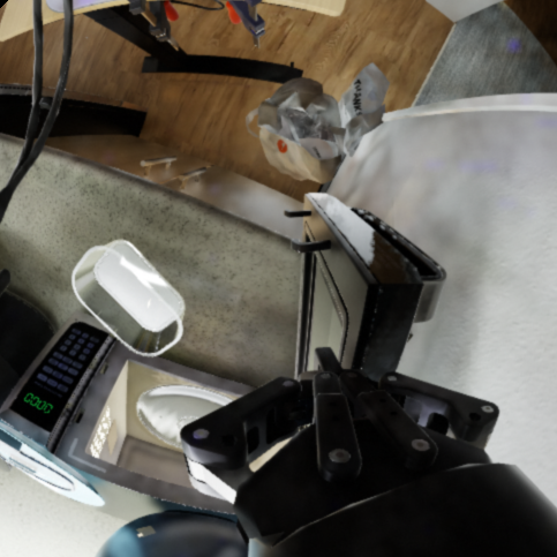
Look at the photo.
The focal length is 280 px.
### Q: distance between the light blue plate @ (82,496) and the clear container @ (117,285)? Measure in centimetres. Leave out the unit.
36.6

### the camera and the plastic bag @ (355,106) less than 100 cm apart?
yes

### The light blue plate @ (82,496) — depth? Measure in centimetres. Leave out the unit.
25.9

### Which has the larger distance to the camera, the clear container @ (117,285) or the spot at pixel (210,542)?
clear container @ (117,285)

